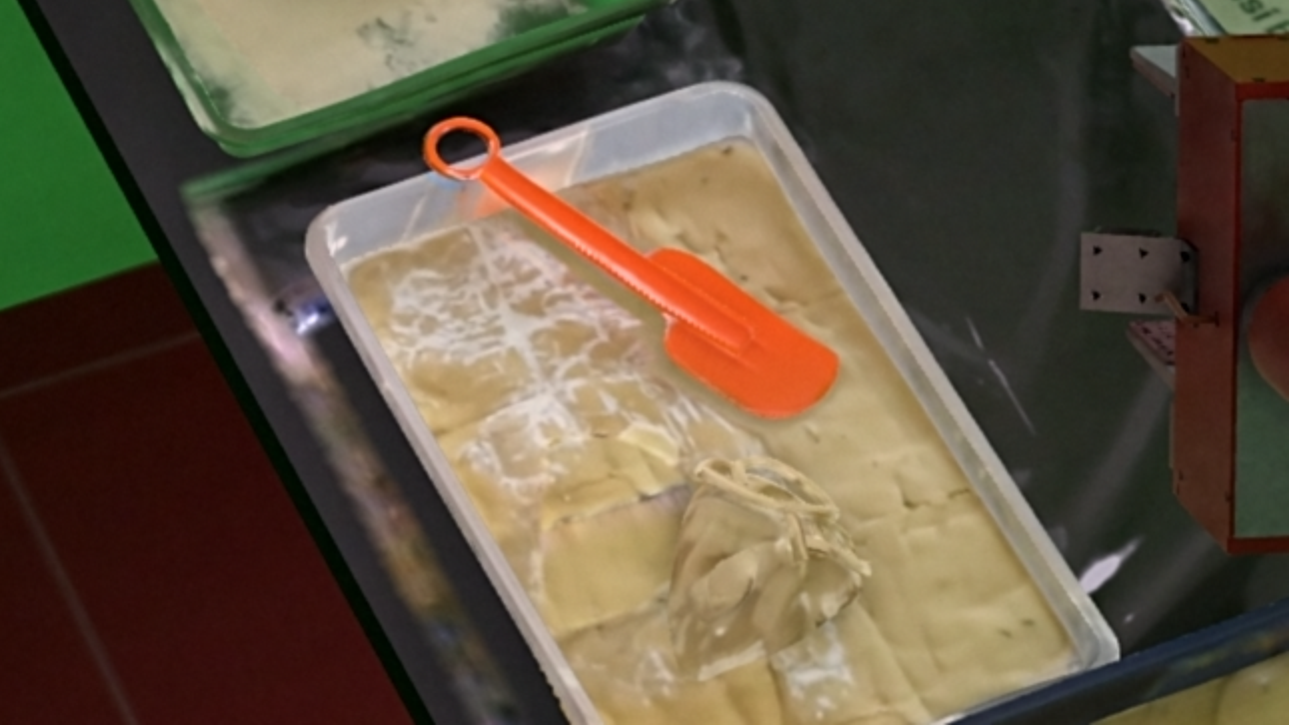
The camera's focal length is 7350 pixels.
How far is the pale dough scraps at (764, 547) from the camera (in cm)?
269.9
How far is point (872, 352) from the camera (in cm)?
276.8
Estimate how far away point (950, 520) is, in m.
2.71
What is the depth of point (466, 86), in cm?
287.2
